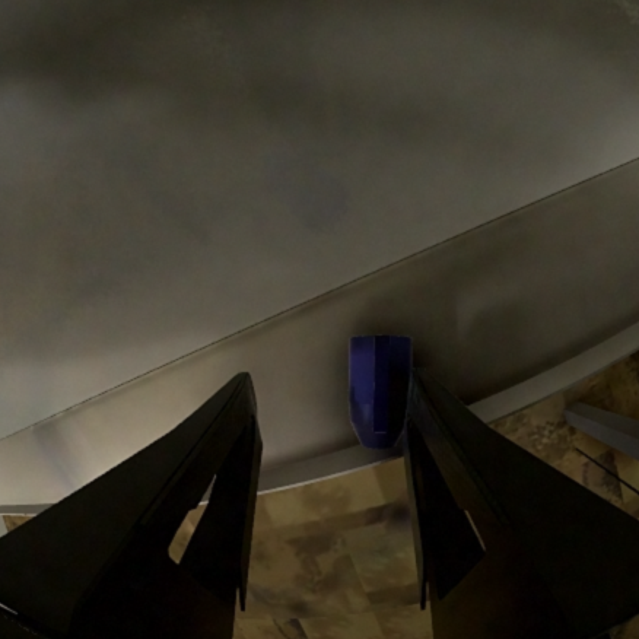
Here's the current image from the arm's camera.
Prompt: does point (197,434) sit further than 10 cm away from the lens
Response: No

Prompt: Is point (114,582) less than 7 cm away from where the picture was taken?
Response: Yes

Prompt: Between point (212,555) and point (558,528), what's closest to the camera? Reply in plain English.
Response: Pretty sure it's point (558,528).

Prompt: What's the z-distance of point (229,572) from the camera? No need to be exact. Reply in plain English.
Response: Maybe 7 cm.

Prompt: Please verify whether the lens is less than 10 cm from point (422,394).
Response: Yes

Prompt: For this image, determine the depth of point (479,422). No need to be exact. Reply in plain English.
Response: It's roughly 6 cm from the lens.

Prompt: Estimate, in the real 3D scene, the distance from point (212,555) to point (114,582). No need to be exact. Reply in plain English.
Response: About 5 cm apart.

